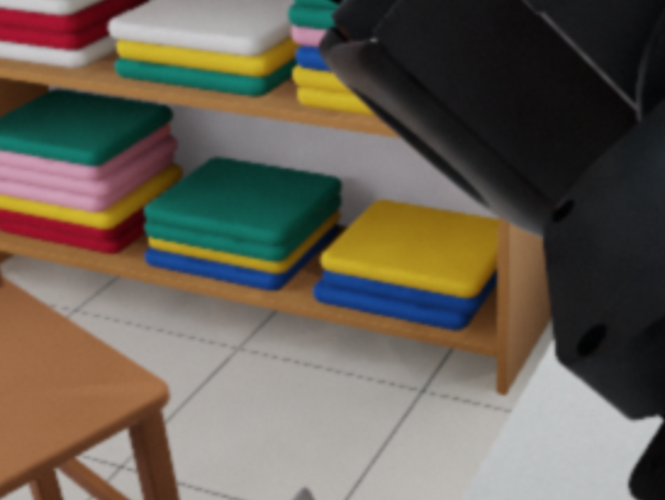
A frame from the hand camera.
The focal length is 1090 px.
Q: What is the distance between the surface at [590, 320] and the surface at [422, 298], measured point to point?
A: 187 centimeters
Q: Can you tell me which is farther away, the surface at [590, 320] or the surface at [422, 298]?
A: the surface at [422, 298]
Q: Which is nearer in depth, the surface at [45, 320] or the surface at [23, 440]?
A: the surface at [23, 440]
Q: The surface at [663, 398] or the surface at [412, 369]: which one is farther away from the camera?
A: the surface at [412, 369]
